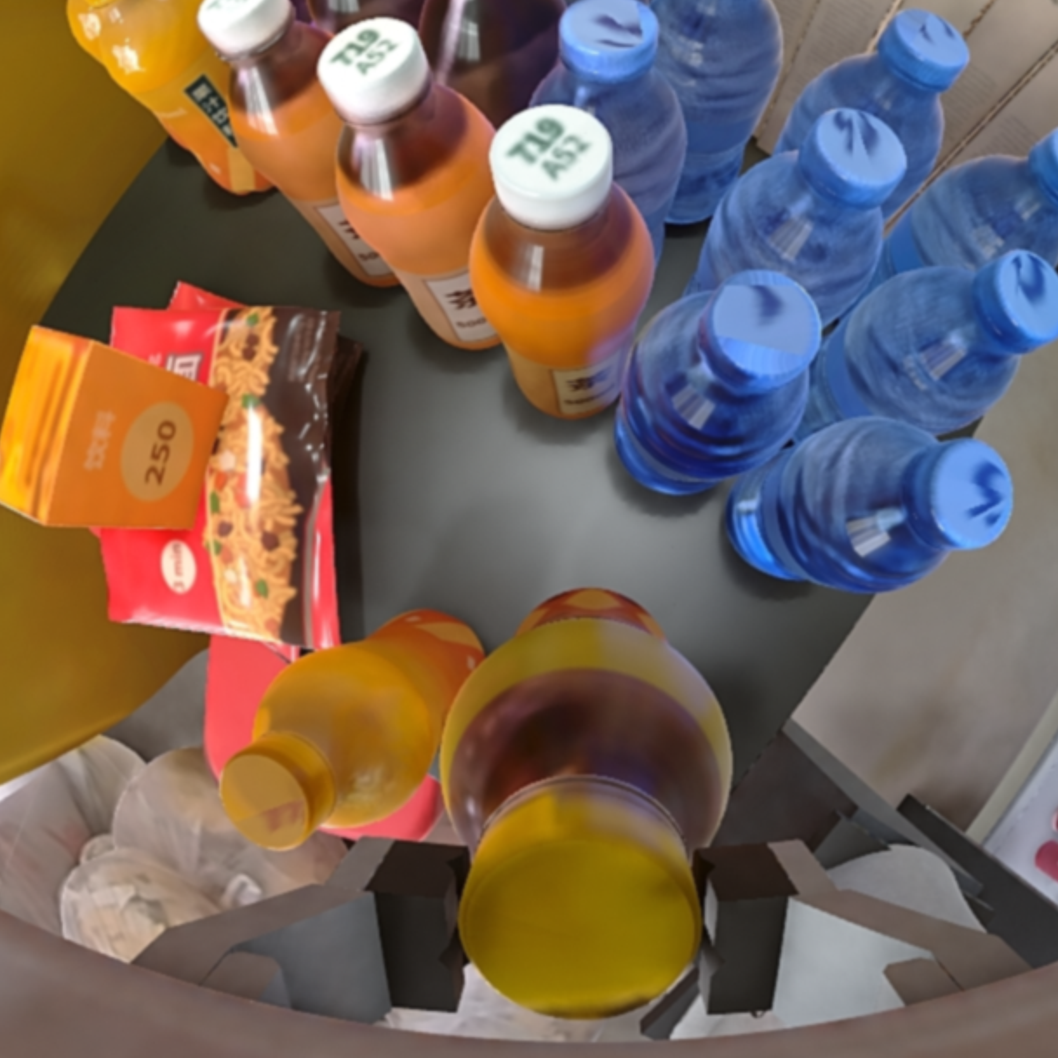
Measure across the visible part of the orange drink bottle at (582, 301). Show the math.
Actual size ≈ 5.7 cm
Edges: (482, 311), (648, 295)
Size in pixels = √((648 - 482)² + (311 - 295)²) = 167 px
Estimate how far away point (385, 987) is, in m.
0.061
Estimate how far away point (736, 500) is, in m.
0.327
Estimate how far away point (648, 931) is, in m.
0.070
